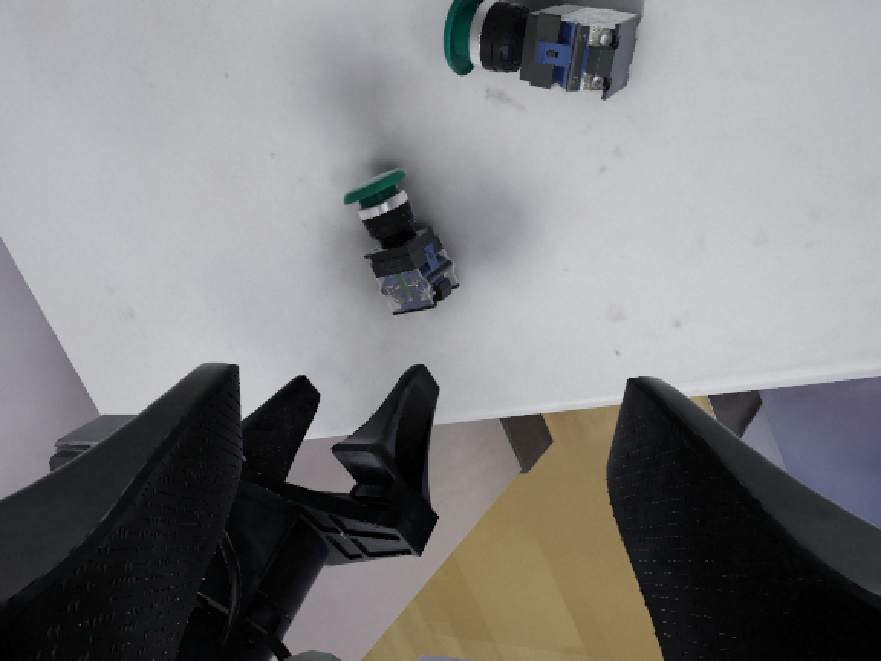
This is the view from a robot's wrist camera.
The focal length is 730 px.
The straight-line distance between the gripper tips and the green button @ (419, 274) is 11.1 inches.
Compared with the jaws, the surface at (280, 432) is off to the left.
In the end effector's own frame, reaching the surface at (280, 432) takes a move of 3.1 inches to the left, 6.6 inches down and 8.6 inches forward.
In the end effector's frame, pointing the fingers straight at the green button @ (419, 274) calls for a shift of 0.1 inches to the left and 3.7 inches down.
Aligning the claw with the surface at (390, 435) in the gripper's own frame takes 0.6 inches to the left and 4.6 inches down.
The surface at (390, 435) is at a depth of 12.3 inches.
